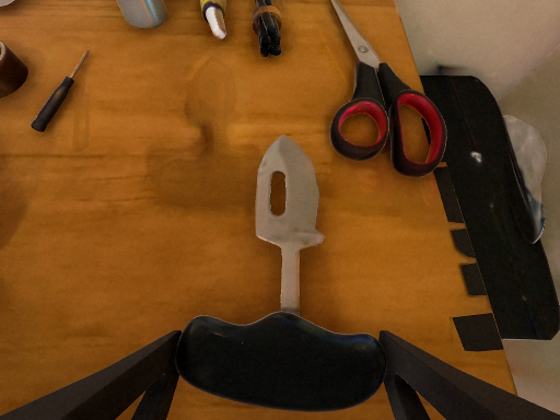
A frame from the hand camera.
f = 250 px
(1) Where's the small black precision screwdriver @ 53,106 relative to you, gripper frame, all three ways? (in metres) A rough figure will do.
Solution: Looks like 0.16 m left, 0.10 m up and 0.10 m forward.
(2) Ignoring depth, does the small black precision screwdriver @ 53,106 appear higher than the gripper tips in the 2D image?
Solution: Yes.
